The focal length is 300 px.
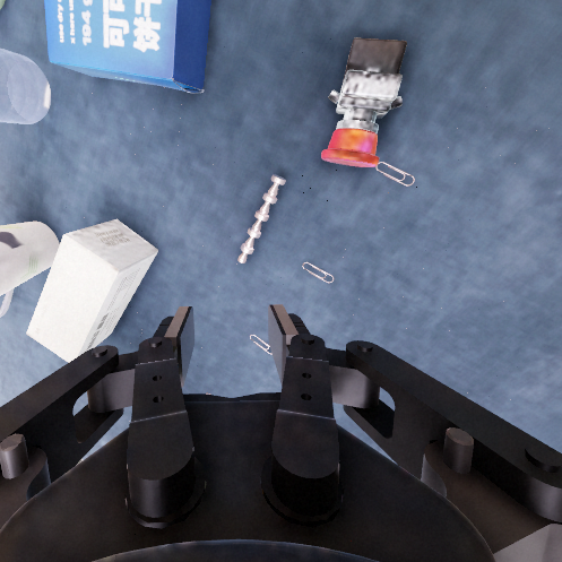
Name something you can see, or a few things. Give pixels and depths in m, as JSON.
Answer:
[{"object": "beaded rod", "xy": [253, 233], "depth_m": 0.245}, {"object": "white box", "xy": [76, 309], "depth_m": 0.234}]

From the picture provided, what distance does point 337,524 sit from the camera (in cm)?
5.7

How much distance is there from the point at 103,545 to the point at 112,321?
28.7cm

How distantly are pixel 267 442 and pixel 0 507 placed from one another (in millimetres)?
56

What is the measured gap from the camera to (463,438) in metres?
0.08

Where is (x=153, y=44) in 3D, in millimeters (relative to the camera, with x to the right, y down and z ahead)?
(-83, -149, 160)

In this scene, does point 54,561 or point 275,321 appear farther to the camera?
point 275,321

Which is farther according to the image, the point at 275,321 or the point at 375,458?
the point at 275,321

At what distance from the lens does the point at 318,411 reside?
0.07 metres

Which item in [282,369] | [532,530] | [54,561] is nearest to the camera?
[54,561]

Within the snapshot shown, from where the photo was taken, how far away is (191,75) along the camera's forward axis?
0.618 ft

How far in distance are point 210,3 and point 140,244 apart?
195 millimetres

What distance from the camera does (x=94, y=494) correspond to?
5.4cm

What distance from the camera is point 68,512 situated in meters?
0.05

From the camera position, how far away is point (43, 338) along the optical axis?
25.2 centimetres

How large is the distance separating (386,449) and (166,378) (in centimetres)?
6.9

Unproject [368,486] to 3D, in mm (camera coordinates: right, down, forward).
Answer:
(14, 37, 65)

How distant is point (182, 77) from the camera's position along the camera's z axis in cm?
17.8
